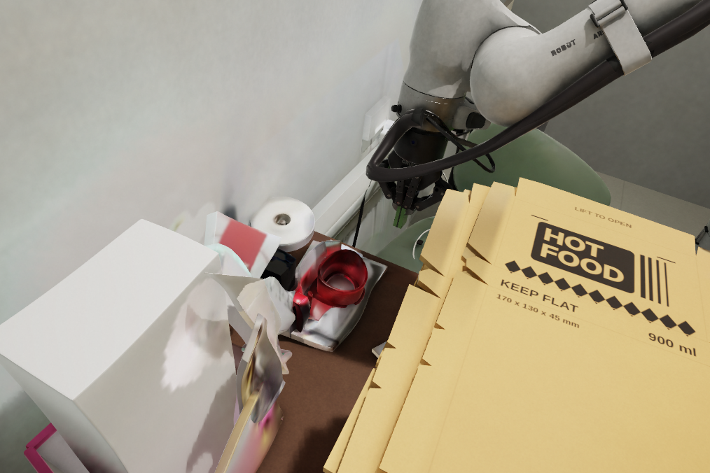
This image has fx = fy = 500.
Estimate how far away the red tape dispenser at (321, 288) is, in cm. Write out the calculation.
Actual size ≈ 9.6 cm
Edge pixels: (305, 256), (331, 307)
Size in pixels = √((331 − 305)² + (307 − 256)²) = 57 px
Depth = focal length × actual size ÷ size in pixels = 500 × 9.6 ÷ 57 = 84.2 cm
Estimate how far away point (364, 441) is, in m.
0.305
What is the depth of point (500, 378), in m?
0.340
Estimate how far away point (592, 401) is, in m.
0.336
